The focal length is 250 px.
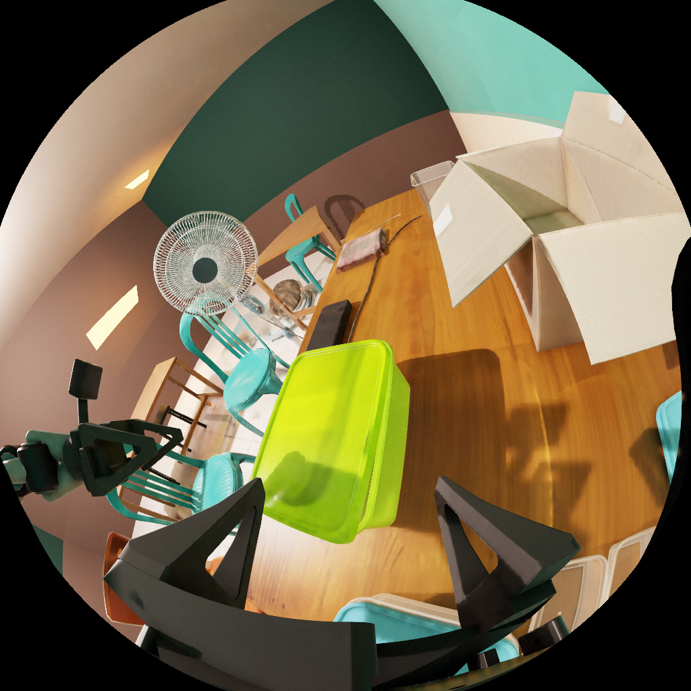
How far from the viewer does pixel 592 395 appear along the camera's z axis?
19.5 cm

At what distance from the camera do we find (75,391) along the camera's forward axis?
0.155 metres

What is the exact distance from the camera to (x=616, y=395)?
0.564 ft

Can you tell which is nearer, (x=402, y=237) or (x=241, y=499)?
(x=241, y=499)

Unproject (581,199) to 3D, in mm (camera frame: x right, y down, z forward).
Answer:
(481, -298, 287)

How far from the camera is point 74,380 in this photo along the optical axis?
0.157 metres

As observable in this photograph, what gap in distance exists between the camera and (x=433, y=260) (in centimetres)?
51.7

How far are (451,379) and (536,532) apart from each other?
301mm

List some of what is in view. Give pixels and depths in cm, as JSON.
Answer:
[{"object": "teal plastic chair", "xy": [222, 469], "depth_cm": 96.4}, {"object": "green plastic container", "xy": [398, 391], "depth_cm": 31.0}, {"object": "green plastic lid", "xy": [349, 388], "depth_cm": 28.4}, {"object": "pink cloth", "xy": [353, 254], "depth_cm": 70.0}, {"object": "electric fan", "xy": [203, 266], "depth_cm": 78.4}]

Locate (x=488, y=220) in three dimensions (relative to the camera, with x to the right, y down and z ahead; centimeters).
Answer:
(16.8, -14.6, 23.6)

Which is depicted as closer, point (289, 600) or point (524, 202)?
point (289, 600)

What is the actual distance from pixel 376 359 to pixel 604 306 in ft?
0.780

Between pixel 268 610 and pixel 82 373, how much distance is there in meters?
0.418

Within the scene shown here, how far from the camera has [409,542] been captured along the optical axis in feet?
0.737

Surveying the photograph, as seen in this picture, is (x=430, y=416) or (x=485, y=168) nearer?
(x=430, y=416)

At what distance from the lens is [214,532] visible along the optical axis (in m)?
0.060

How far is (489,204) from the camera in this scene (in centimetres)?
24.2

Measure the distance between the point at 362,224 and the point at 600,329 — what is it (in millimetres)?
896
